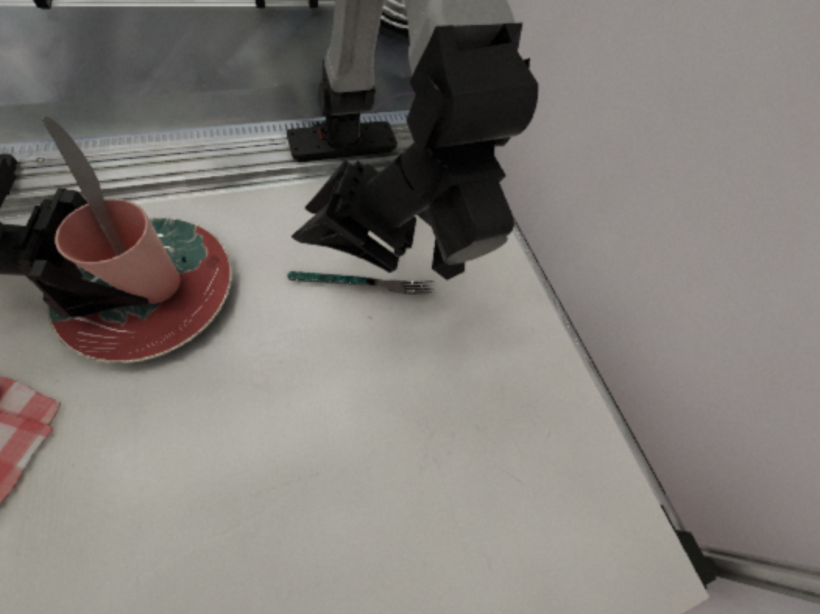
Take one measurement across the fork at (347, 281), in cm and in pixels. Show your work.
Physical size ≈ 21.3 cm
Endpoints: (286, 275), (427, 289)
Apparent size = √((427 - 286)² + (289 - 275)²) = 142 px
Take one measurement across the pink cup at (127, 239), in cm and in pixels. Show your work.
Physical size ≈ 8.7 cm
Endpoints: (104, 280), (144, 212)
Apparent size = √((144 - 104)² + (280 - 212)²) = 79 px
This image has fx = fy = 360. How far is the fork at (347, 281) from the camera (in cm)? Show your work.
Depth = focal length · physical size / apparent size = 360 · 21.3 / 142 = 54.0 cm
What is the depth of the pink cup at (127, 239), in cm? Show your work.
Depth = focal length · physical size / apparent size = 360 · 8.7 / 79 = 39.6 cm
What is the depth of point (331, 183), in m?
0.404
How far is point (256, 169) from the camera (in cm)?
62.8
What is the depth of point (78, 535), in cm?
36.6
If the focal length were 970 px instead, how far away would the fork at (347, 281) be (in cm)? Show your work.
Depth = focal length · physical size / apparent size = 970 · 21.3 / 142 = 145.5 cm
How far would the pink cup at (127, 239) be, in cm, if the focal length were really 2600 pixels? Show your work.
Depth = focal length · physical size / apparent size = 2600 · 8.7 / 79 = 286.3 cm
